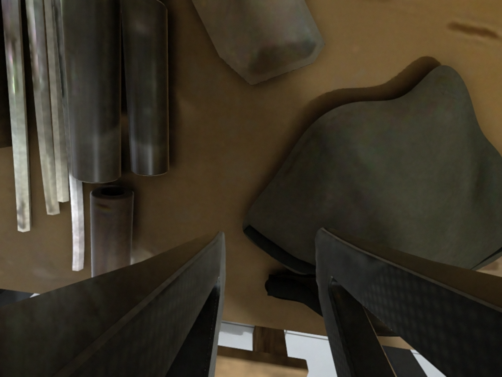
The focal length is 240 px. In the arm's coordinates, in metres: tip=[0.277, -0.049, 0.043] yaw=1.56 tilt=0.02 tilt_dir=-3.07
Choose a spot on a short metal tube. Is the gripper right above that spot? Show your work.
Short metal tube: pixel (106, 218)
Where the gripper would land: (262, 185)
Error right in the picture: about -0.076 m
Error up in the picture: about -0.011 m
Picture right, in the arm's axes = (cos(yaw), sin(yaw)) = (cos(1.56), sin(1.56)) = (0.011, 1.000)
Picture up, in the arm's axes = (-sin(yaw), cos(yaw)) = (-1.000, 0.011)
Move = error right * picture right + error up * picture up = -0.076 * (0.011, 1.000) + (-0.011) * (-1.000, 0.011) = (0.010, -0.076) m
Target = tip + move = (0.277, -0.049) + (0.010, -0.076) = (0.287, -0.125) m
Distance to move = sqrt(0.010^2 + (-0.076)^2) = 0.077 m
Lined up (within 0.02 m)? 0.077 >= 0.02, so no
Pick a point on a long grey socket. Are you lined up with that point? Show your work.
Long grey socket: pixel (90, 156)
Where the gripper would land: (262, 185)
Error right in the picture: about -0.077 m
Error up in the picture: about 0.019 m
Picture right, in the arm's axes = (cos(yaw), sin(yaw)) = (cos(1.56), sin(1.56)) = (0.011, 1.000)
Picture up, in the arm's axes = (-sin(yaw), cos(yaw)) = (-1.000, 0.011)
Move = error right * picture right + error up * picture up = -0.077 * (0.011, 1.000) + 0.019 * (-1.000, 0.011) = (-0.020, -0.077) m
Target = tip + move = (0.277, -0.049) + (-0.020, -0.077) = (0.257, -0.126) m
Distance to move = sqrt((-0.020)^2 + (-0.077)^2) = 0.080 m
Lined up (within 0.02 m)? 0.080 >= 0.02, so no
